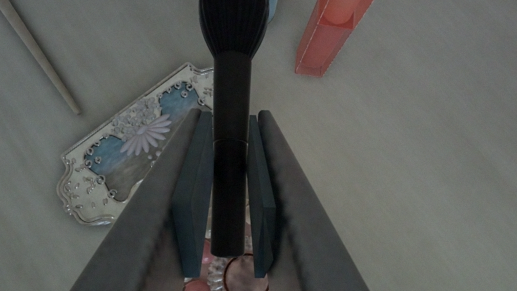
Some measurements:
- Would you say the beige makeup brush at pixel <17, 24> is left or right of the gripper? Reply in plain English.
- To bring the tool in line with the beige makeup brush at pixel <17, 24>, nudge it left.
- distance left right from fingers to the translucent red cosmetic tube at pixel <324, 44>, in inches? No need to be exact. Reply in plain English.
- The horizontal offset in the image from the tool tip to the translucent red cosmetic tube at pixel <324, 44> is 2 inches to the right.
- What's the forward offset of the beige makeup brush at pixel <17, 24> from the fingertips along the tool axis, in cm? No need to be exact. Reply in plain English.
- Only counting the approach direction, the beige makeup brush at pixel <17, 24> is forward of the fingertip plane by 12 centimetres.
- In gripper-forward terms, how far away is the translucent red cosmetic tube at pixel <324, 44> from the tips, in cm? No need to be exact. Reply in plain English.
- Projected onto the approach axis, the distance from the fingertips to the translucent red cosmetic tube at pixel <324, 44> comes to 8 centimetres.
